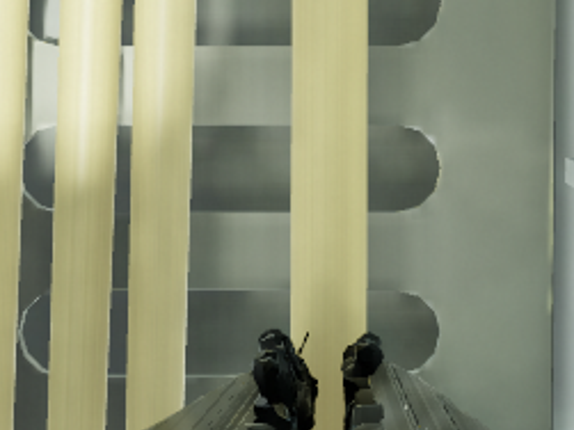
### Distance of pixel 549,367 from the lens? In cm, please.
14.4cm

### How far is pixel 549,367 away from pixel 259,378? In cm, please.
7.0cm

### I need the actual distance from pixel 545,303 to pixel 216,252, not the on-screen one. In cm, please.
3.9cm

